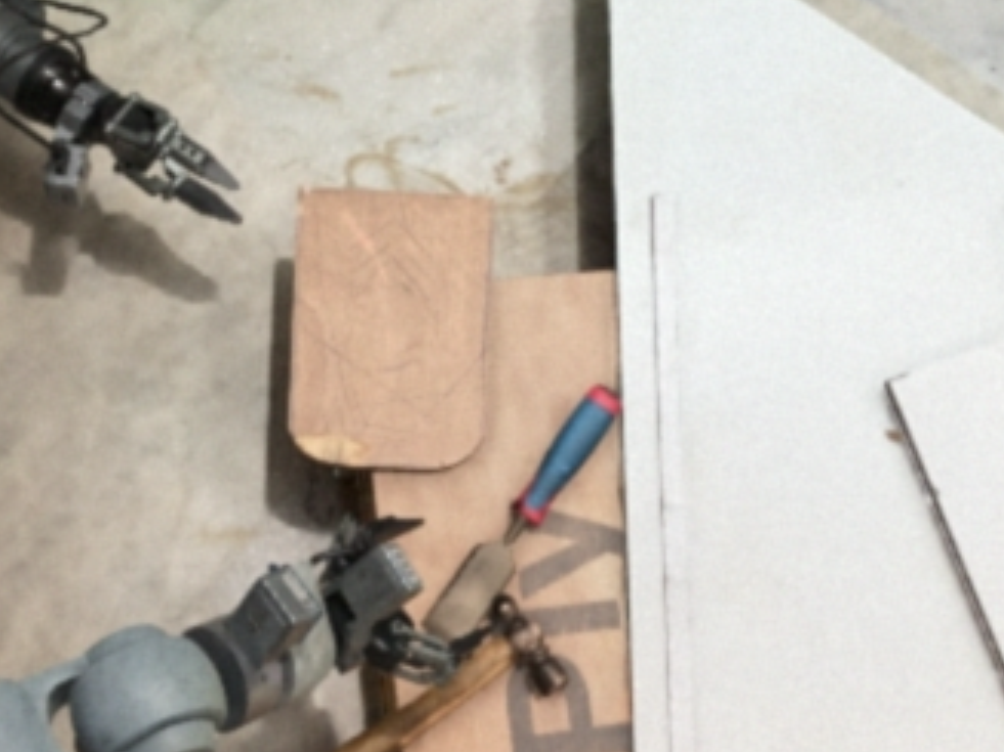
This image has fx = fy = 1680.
Measured side to side, is the wooden board at (369, 397) larger than 0.33 metres? (Y/N)
=> N.
what length is the wooden board at (369, 397)
Reply in plain English.
=> Measured along its longest side, the wooden board at (369, 397) is about 0.26 metres.
